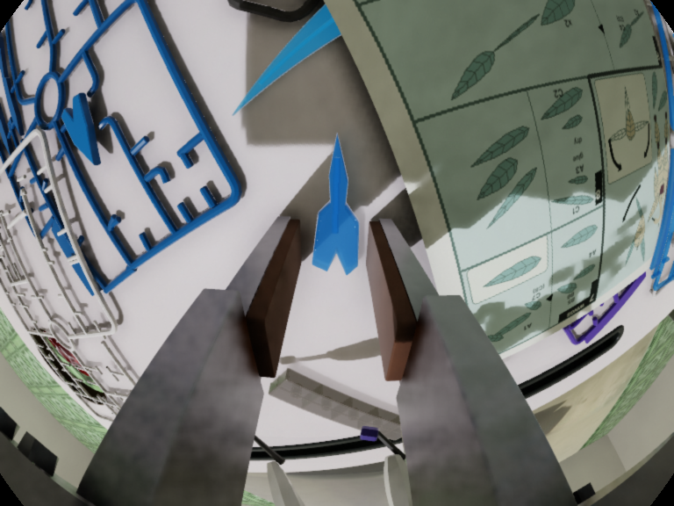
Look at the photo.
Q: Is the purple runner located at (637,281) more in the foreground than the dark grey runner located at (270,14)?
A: No.
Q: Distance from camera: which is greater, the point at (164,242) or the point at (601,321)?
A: point at (601,321)
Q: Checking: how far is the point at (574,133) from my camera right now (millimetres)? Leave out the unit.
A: 60
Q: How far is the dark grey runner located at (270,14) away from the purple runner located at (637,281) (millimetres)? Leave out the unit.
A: 210
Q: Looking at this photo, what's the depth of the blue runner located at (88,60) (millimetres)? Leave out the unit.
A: 51
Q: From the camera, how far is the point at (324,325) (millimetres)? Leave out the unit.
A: 101
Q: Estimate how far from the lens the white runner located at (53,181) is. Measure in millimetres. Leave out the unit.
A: 66
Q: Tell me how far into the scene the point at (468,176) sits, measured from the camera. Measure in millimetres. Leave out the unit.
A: 69
